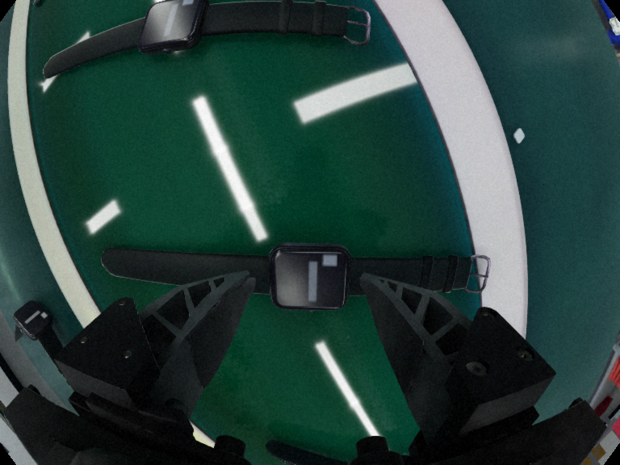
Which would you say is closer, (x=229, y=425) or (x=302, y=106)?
(x=302, y=106)

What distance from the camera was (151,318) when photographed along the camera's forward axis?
0.223ft

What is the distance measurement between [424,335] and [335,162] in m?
0.090

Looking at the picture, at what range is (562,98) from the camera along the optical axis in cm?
10.4

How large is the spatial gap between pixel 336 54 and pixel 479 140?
9.0 cm

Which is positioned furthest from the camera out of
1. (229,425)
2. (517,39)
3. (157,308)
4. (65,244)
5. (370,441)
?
(229,425)

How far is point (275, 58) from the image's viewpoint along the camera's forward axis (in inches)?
4.35

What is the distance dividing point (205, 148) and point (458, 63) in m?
0.146

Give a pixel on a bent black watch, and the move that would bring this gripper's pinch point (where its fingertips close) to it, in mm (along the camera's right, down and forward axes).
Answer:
(39, 324), offset (-255, 63, 12)

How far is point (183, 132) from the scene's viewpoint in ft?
0.394

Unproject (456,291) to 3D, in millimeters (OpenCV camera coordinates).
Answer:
(92, 37, 142)

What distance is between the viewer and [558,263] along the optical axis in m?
0.136

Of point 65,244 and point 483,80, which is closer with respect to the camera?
point 483,80

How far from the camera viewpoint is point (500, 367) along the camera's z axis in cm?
3.9

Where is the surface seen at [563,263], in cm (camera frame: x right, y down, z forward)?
(20.4, 2.5, 13.6)

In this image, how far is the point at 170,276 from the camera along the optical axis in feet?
0.443

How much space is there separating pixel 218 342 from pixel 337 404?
0.142 metres

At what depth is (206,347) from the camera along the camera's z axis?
70 millimetres
